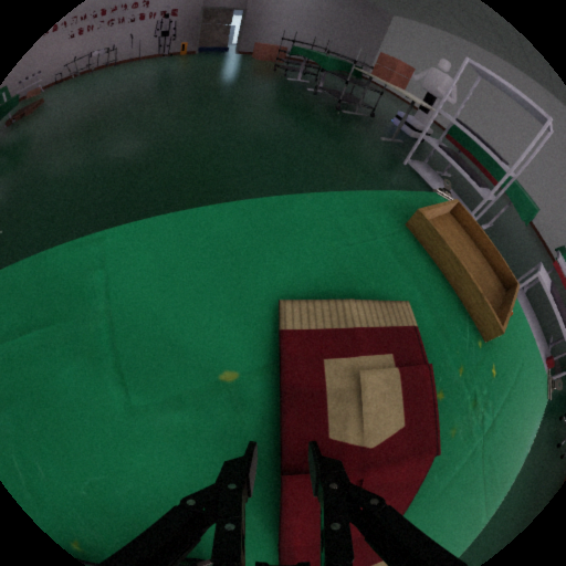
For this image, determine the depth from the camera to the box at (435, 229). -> roughly 0.30 meters
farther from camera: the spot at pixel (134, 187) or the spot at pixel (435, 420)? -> the spot at pixel (134, 187)
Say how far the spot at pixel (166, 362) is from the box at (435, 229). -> roughly 0.38 meters
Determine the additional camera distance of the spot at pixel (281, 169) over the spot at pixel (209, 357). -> roughly 1.32 meters
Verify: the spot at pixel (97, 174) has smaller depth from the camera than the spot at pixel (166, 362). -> no
